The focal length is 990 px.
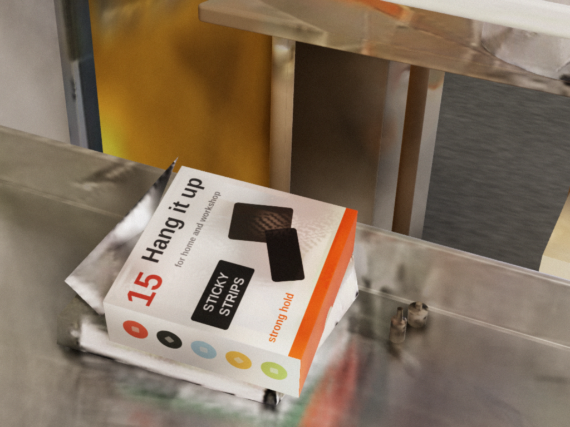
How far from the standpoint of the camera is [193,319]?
756mm

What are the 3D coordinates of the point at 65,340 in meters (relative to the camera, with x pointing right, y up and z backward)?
(-0.184, -0.107, -0.836)

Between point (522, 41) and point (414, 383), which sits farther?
point (522, 41)

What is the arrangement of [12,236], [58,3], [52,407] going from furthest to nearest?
[58,3]
[12,236]
[52,407]

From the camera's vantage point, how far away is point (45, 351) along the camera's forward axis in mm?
834

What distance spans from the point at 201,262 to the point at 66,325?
13.2cm

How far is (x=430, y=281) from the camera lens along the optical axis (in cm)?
87.4

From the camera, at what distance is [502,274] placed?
839mm

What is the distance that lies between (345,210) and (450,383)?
0.167 meters

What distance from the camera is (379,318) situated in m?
0.876

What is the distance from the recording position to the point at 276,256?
31.58 inches

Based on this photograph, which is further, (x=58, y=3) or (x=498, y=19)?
(x=58, y=3)

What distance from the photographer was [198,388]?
80.3 cm

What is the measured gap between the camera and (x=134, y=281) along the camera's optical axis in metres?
0.780

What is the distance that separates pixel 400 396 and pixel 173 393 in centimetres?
18.3

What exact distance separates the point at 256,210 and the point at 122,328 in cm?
15.0

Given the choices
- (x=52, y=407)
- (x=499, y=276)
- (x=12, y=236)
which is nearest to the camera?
(x=52, y=407)

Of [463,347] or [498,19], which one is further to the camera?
[463,347]

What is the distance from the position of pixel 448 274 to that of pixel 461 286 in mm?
15

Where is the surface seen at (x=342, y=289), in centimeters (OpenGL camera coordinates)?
(5.0, -6.7, -86.8)

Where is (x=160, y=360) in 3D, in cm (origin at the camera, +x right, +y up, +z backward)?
(-10.2, -12.0, -81.0)

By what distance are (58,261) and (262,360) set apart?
275mm

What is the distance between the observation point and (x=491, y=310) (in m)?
0.864
